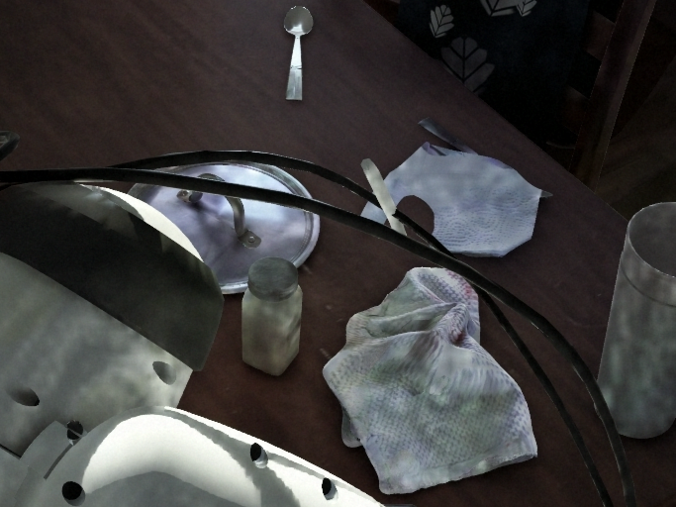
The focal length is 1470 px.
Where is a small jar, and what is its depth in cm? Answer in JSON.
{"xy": [270, 347], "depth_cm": 125.2}
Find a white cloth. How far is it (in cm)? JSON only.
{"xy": [469, 422], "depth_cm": 122.7}
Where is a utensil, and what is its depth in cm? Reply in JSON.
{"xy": [296, 21], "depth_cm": 165.5}
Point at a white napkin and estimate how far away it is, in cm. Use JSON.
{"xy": [506, 203], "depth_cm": 143.3}
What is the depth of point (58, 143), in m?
1.494
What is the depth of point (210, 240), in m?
1.385
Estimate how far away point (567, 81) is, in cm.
183.3
